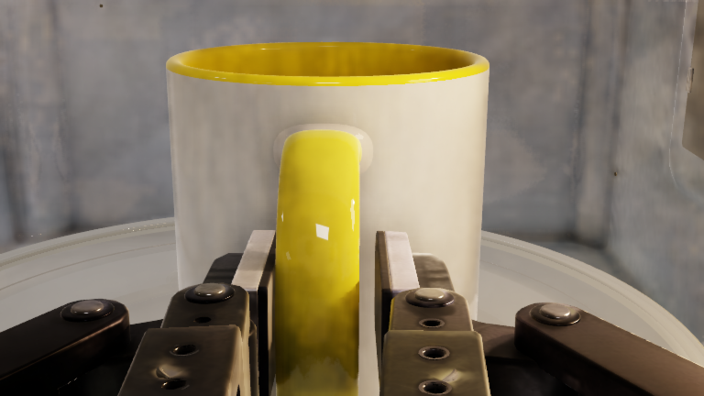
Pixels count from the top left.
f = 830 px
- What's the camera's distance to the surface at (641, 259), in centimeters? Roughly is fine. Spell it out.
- thirty-three centimetres
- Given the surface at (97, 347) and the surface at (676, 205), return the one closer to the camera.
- the surface at (97, 347)
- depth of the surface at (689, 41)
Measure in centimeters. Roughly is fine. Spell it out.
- twenty-seven centimetres
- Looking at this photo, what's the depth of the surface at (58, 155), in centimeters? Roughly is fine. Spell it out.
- thirty-nine centimetres
